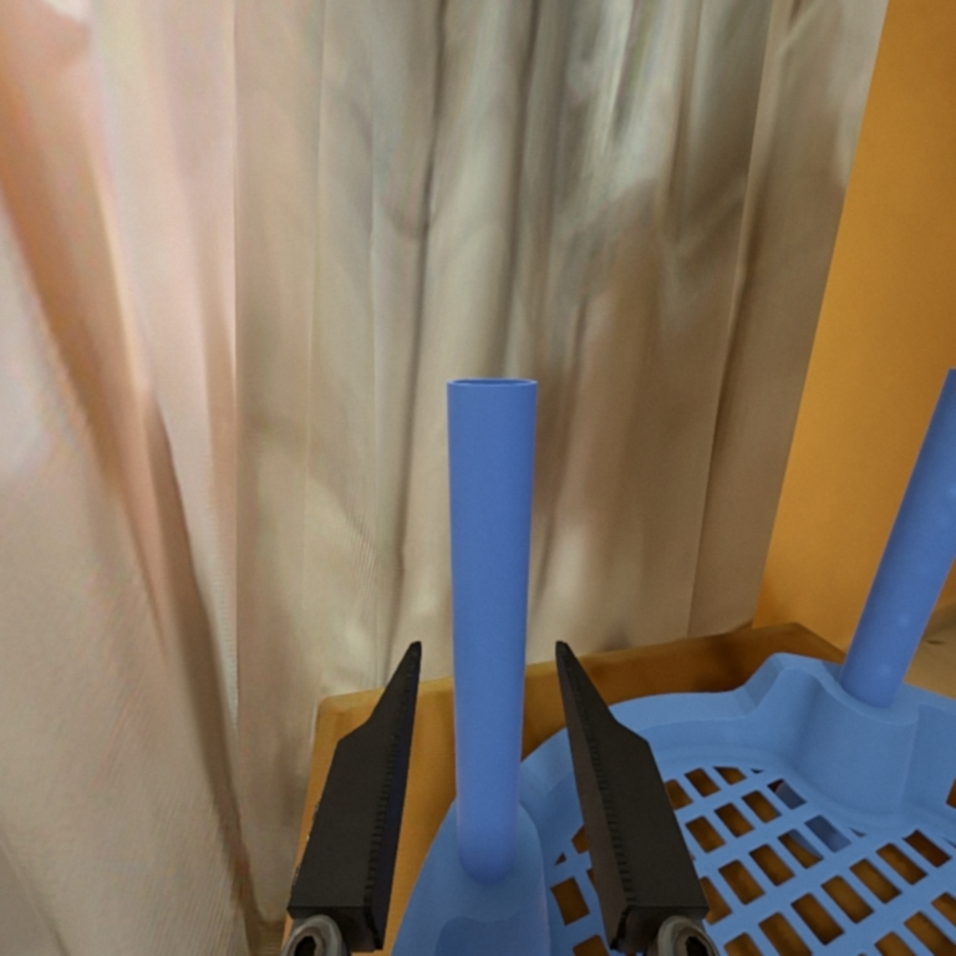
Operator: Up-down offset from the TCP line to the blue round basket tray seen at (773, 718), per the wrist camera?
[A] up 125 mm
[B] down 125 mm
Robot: [B]
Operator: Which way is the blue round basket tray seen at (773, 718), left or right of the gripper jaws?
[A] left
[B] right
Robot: [B]
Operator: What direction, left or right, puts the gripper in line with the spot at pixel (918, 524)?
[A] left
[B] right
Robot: [B]
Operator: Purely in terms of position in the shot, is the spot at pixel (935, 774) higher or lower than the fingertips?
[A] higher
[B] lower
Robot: [B]
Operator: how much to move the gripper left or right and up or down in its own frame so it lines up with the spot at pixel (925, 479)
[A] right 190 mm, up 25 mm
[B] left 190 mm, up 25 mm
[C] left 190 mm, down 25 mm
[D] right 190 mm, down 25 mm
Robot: [A]
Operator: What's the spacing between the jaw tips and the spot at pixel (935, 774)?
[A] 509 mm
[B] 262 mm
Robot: [B]
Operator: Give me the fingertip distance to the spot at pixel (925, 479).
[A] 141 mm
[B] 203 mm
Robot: [B]
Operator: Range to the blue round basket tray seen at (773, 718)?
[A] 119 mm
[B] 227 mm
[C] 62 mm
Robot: [B]
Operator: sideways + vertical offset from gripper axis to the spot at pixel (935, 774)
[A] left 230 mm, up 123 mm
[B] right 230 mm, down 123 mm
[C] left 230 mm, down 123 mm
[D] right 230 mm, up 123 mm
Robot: [B]
